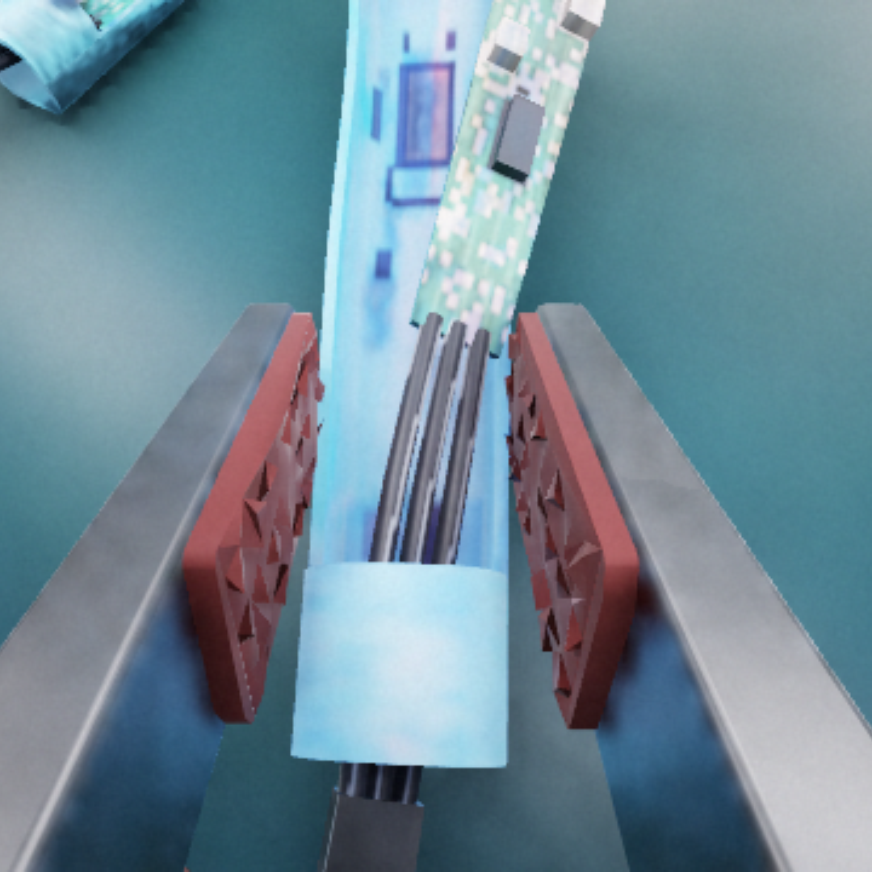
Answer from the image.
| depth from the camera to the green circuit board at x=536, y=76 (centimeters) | 9 |
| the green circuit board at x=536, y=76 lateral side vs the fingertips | right |
